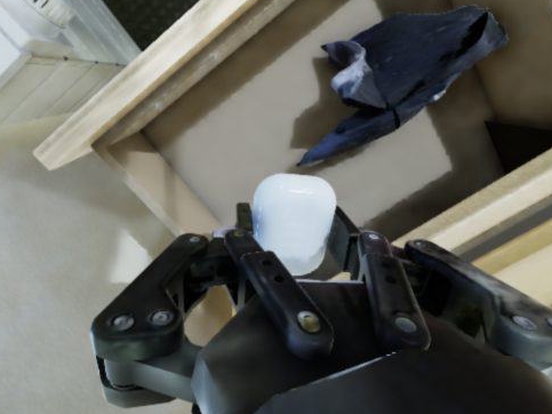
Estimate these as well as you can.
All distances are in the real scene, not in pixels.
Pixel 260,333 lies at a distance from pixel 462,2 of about 34.9 cm.
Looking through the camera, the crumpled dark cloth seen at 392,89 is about 26.3 cm away.
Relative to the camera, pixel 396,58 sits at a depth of 26.7 cm.
